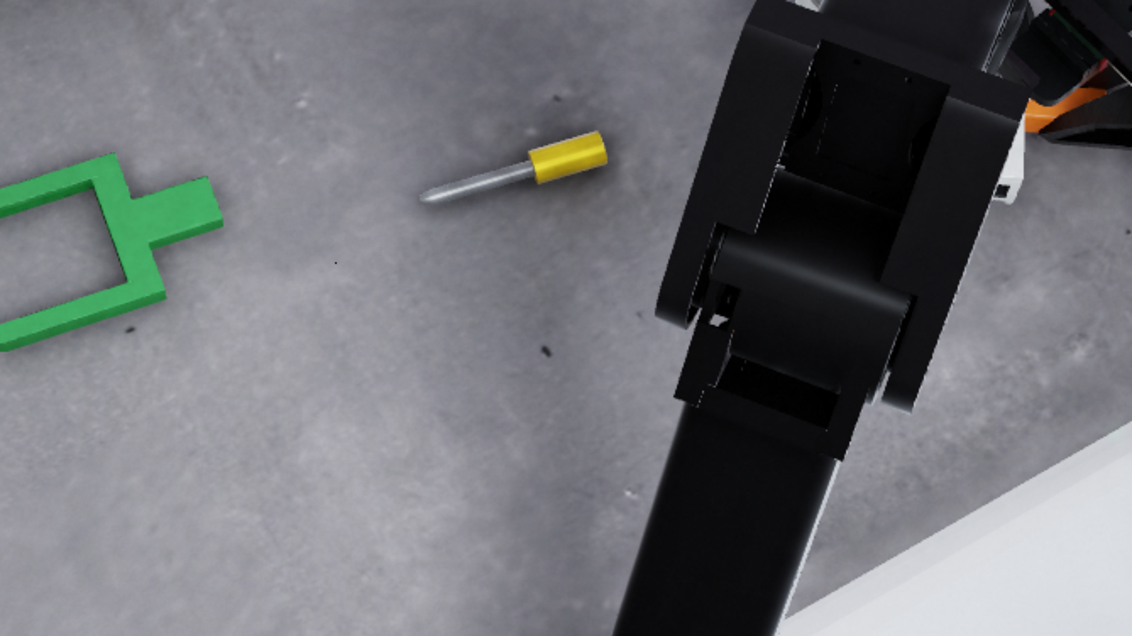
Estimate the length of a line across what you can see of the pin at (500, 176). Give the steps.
Physical size ≈ 8.3 cm
Edges: (421, 200), (604, 146)
Size in the image = √((604 − 421)² + (200 − 146)²) = 191 px
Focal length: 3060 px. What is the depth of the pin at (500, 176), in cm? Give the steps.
Depth = focal length × physical size ÷ size in the image = 3060 × 8.3 ÷ 191 = 133.0 cm
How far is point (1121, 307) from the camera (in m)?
1.323
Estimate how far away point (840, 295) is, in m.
0.920
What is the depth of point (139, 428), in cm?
129.2
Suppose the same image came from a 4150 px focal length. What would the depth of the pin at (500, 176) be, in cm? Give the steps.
Depth = focal length × physical size ÷ size in the image = 4150 × 8.3 ÷ 191 = 180.3 cm
